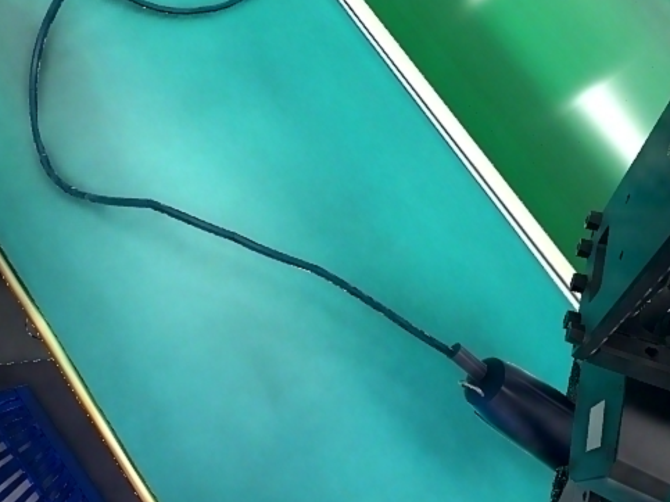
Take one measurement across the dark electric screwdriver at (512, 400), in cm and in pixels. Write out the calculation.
Actual span ≈ 3.9 cm
Opposite edges: (494, 429), (530, 374)
Span in the image = sqrt((530 - 494)^2 + (429 - 374)^2) = 66 px
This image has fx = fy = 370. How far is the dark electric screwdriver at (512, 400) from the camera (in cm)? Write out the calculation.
Distance = focal length * actual span / span in the image = 370 * 3.9 / 66 = 21.9 cm
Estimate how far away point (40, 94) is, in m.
0.282
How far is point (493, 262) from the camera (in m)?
0.340
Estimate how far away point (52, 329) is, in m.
0.244
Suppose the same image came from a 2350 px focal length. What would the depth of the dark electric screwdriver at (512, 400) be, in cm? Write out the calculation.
Distance = focal length * actual span / span in the image = 2350 * 3.9 / 66 = 138.9 cm
